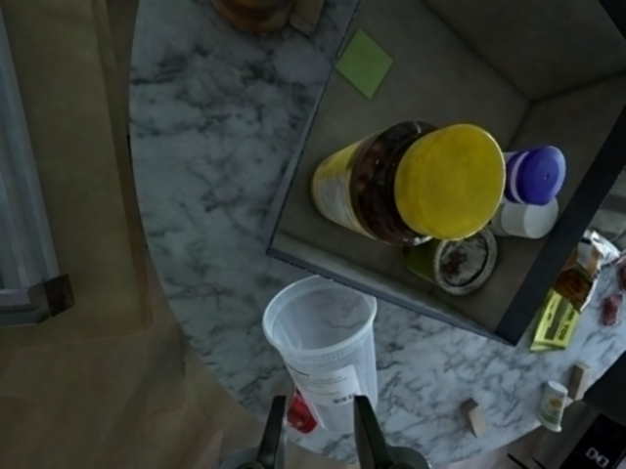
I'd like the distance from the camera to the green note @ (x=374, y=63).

23.8 cm

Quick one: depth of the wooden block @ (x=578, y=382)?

44.2 cm

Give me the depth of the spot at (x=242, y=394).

28.3 cm

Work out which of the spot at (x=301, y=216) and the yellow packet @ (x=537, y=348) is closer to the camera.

The spot at (x=301, y=216)

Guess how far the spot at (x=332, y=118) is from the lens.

24.1 cm

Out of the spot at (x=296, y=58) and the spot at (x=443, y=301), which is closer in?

The spot at (x=296, y=58)

